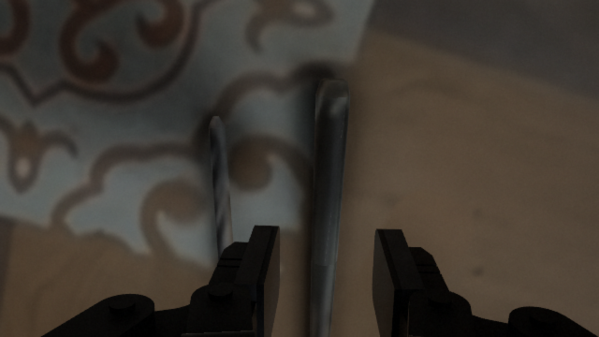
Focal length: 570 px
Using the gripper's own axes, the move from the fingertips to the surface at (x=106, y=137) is 2.8 inches left, 1.1 inches up and 1.5 inches forward.
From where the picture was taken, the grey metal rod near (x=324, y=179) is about 7.0 inches away.
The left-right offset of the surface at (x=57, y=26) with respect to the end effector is 3.3 inches left.
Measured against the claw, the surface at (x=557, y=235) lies right.
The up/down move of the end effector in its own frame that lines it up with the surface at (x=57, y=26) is 2.4 inches up.
